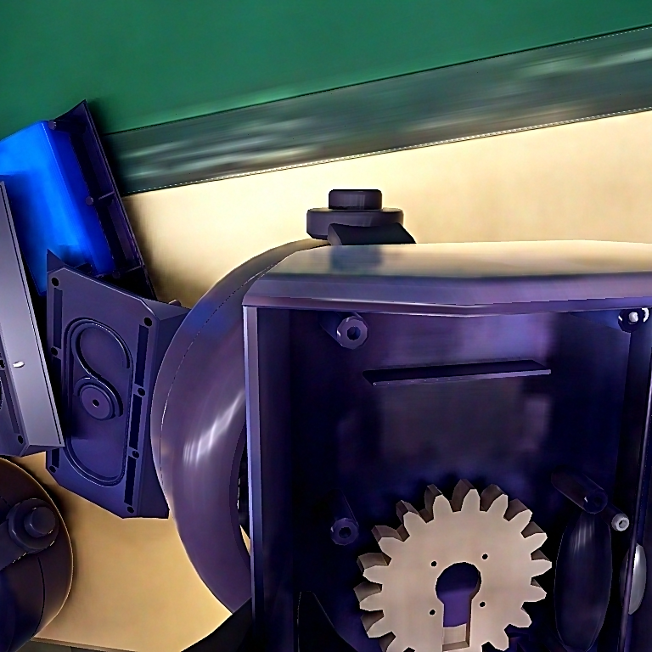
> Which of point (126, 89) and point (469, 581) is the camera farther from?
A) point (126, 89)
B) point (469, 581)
A) point (126, 89)
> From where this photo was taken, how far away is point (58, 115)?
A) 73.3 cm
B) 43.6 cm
B) 43.6 cm
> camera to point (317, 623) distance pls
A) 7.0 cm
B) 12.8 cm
B) 12.8 cm
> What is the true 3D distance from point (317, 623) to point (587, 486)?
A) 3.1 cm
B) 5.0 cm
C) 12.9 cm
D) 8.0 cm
D) 8.0 cm
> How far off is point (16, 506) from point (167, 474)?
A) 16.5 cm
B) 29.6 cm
B) 29.6 cm
